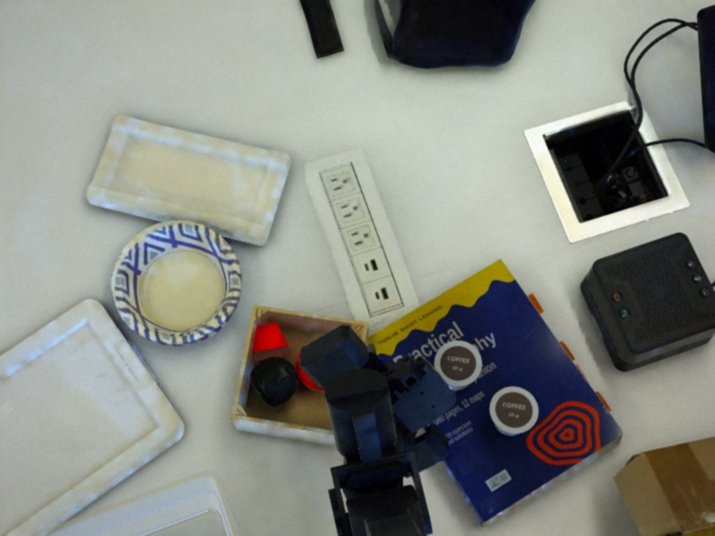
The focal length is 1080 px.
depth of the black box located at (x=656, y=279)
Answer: 1.21 metres
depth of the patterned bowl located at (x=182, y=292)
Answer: 1.28 metres
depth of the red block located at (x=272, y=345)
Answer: 1.22 metres
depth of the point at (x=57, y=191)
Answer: 1.33 metres
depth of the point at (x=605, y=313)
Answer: 1.21 metres
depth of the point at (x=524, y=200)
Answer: 1.32 metres
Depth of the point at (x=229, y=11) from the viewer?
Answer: 1.42 metres
